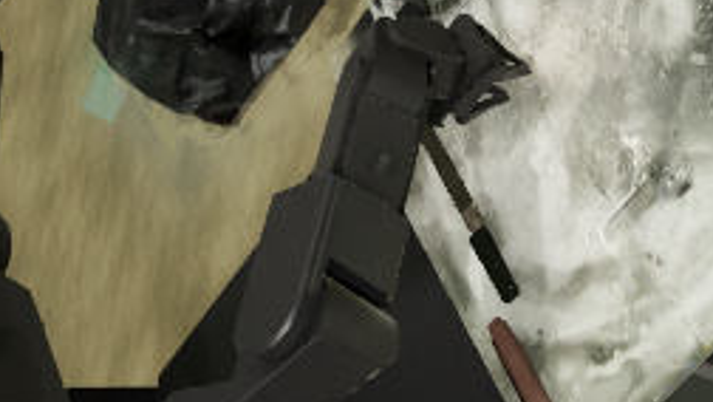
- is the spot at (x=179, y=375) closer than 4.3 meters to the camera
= Yes
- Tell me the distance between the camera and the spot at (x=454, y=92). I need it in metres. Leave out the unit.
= 1.56
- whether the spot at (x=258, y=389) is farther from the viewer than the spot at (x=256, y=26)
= No
